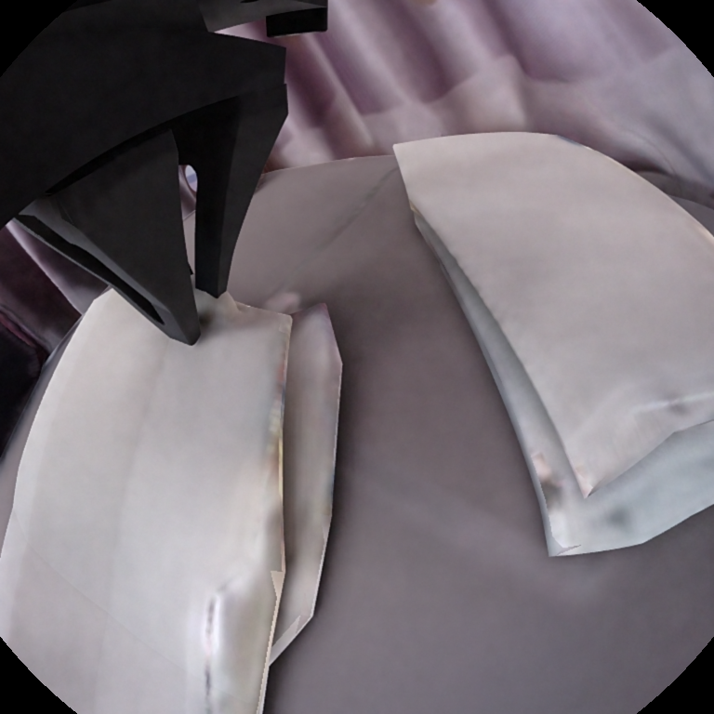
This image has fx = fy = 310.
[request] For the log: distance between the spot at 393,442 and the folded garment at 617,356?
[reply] 7.1 cm
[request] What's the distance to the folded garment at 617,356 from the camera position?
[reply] 6.5 cm
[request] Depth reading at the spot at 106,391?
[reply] 9.1 cm
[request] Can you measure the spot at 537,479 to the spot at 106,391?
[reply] 14.4 cm
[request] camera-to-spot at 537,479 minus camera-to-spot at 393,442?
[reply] -2.4 cm
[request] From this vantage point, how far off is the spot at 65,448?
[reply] 8.0 cm
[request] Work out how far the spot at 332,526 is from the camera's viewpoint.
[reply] 7.8 cm
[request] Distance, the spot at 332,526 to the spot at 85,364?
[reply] 11.8 cm
